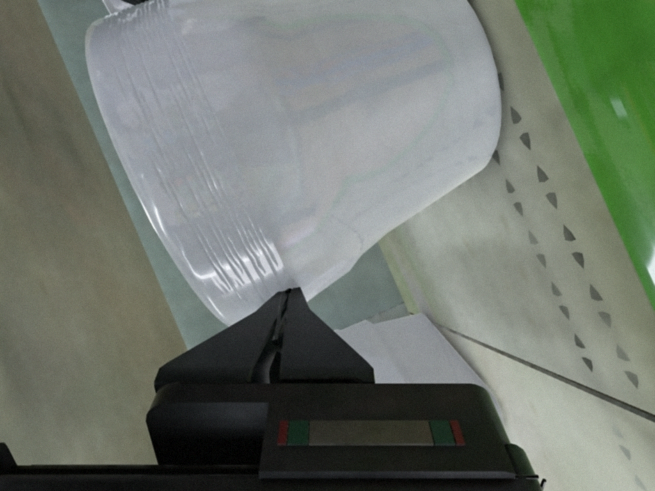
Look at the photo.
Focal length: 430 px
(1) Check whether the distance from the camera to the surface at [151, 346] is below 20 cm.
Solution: nope
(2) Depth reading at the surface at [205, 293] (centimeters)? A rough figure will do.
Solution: It's 15 cm away.
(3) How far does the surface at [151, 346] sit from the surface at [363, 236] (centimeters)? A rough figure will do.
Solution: I'd say 32 cm.
